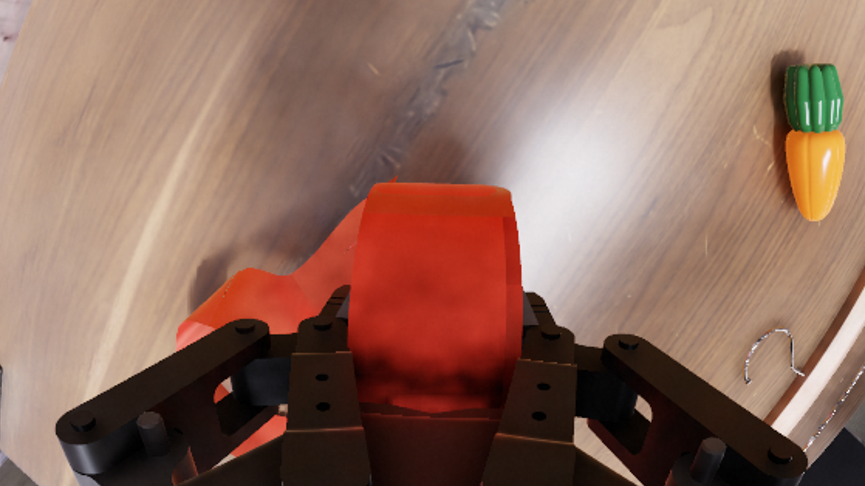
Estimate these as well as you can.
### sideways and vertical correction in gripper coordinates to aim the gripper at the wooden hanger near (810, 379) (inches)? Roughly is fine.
11 right / 5 down

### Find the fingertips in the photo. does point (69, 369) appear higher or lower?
lower

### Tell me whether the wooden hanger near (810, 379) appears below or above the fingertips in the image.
below

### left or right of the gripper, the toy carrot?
right

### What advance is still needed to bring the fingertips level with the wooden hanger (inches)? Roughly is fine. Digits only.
4

